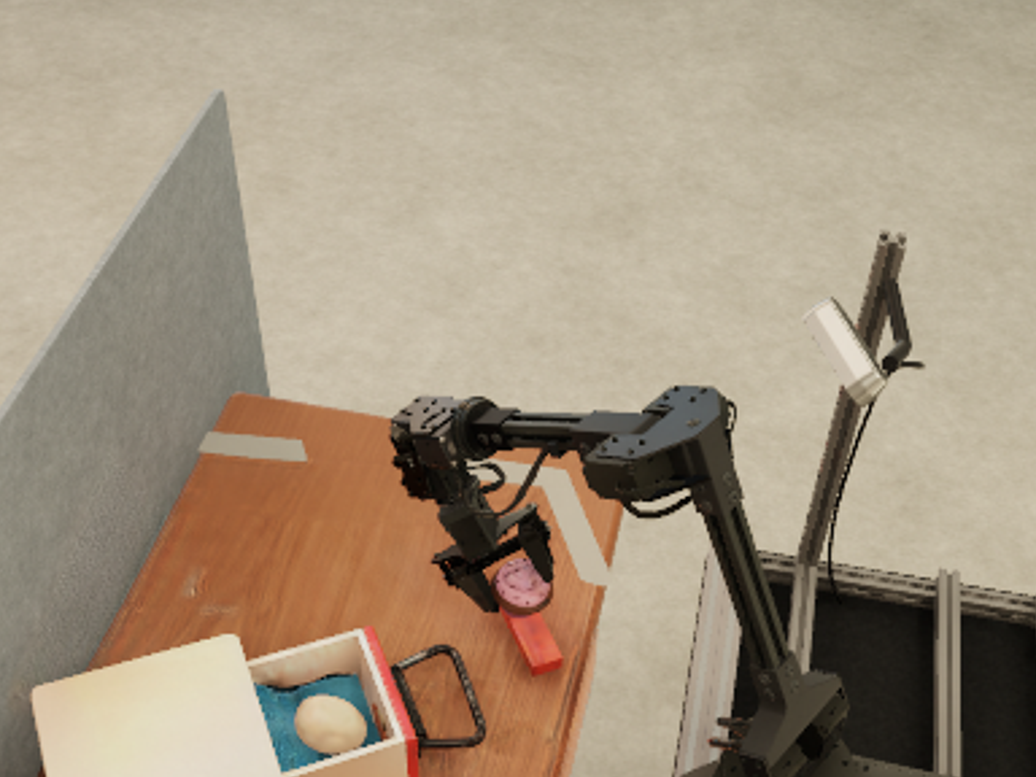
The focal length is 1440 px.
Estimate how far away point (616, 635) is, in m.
2.106
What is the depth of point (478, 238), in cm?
269.1
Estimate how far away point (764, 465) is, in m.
2.361
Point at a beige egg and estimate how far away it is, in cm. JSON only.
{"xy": [335, 727], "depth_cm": 109.3}
